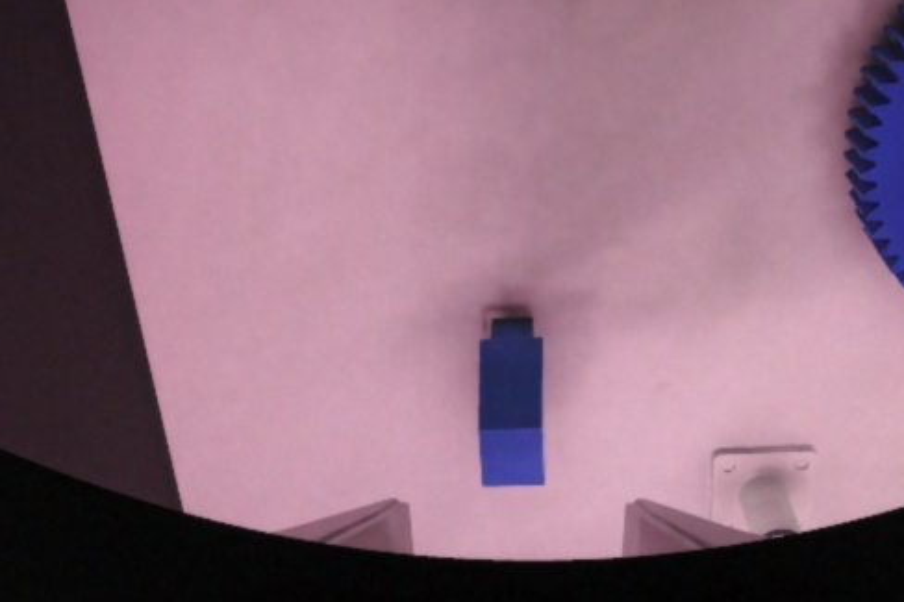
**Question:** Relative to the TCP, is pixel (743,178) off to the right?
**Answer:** Yes

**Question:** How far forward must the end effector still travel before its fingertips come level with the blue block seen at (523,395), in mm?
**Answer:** In the pointing direction, the distance still to close between the jaws and the blue block seen at (523,395) is 28 mm.

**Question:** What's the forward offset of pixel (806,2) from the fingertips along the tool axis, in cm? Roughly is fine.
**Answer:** The forward offset of pixel (806,2) from the gripper's fingertips along the gripper's axis is 6 cm.

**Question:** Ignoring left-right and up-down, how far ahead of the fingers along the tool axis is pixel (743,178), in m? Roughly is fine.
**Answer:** The approach depth from the fingertips to pixel (743,178) is about 0.05 m.

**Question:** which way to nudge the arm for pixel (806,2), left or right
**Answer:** With respect to the fingers, pixel (806,2) is located on the right.

